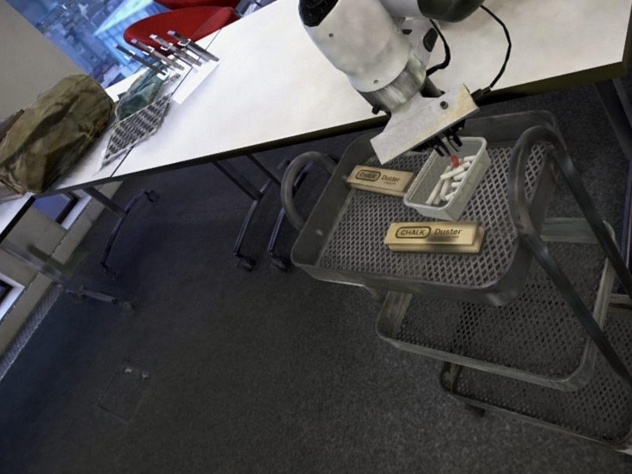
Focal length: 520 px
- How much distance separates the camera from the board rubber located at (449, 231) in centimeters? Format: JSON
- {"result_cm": 72.9}
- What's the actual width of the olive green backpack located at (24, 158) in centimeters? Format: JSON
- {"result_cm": 27.1}
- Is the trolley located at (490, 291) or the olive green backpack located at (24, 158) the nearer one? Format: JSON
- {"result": "trolley"}
